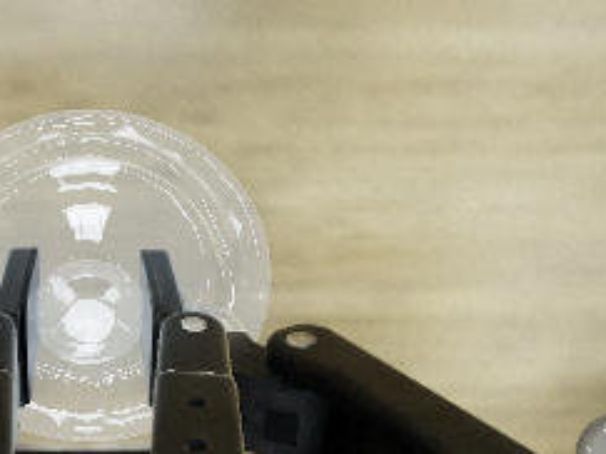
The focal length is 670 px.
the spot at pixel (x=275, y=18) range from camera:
166 mm.
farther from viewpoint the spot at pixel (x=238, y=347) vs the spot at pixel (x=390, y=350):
The spot at pixel (x=390, y=350).
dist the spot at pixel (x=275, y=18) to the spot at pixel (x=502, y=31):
55 mm.
